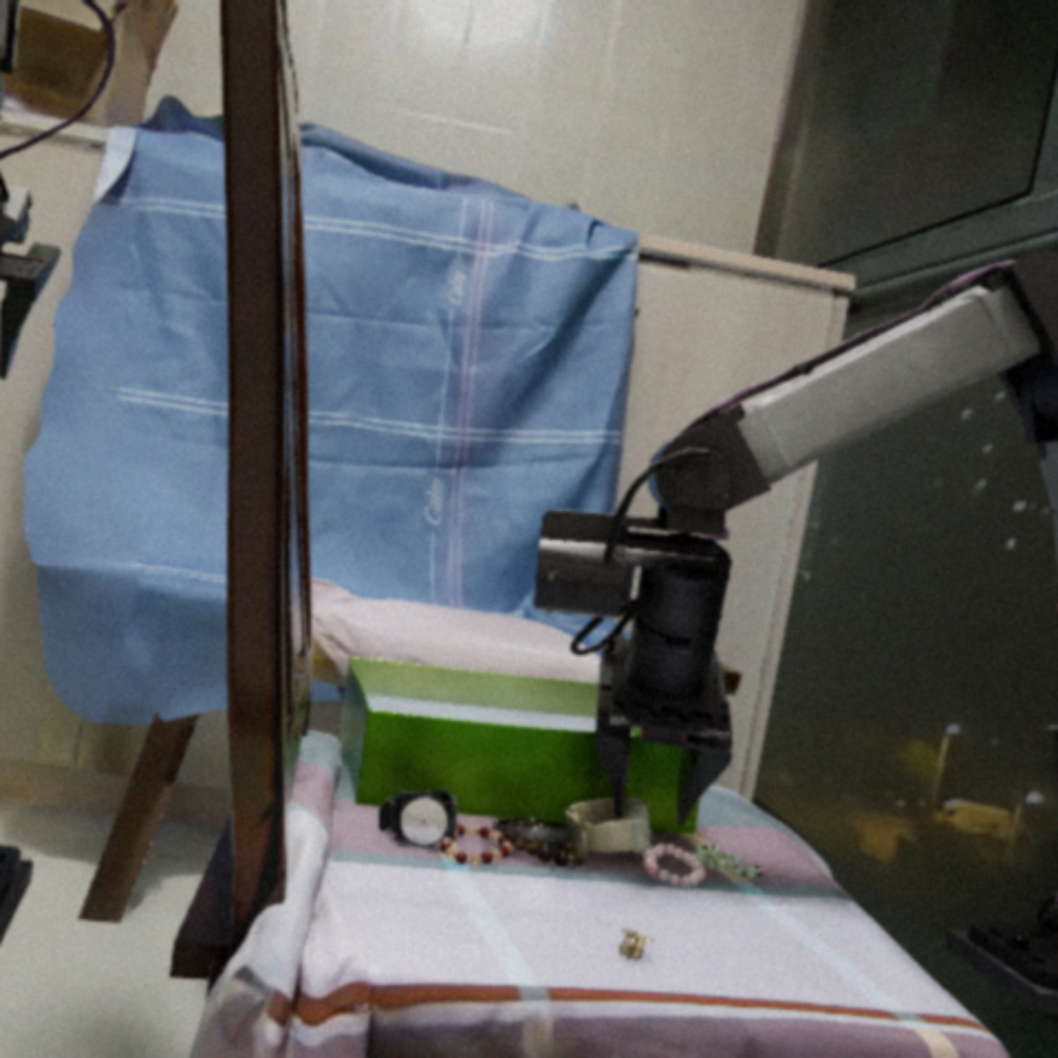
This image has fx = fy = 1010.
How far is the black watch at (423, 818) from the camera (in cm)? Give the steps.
Physical size: about 5.7 cm
Edge pixels: (379, 822), (456, 816)
Apparent size = sqrt((456 - 379)^2 + (822 - 816)^2) = 77 px
Distance = focal length * physical size / apparent size = 1010 * 5.7 / 77 = 74.8 cm
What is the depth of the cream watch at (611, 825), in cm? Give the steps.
Physical size: about 5.4 cm
Edge pixels: (573, 825), (648, 825)
Apparent size = 648 - 573 = 75 px
Distance = focal length * physical size / apparent size = 1010 * 5.4 / 75 = 72.7 cm
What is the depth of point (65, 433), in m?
1.51
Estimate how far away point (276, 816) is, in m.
0.52
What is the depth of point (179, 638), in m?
1.43
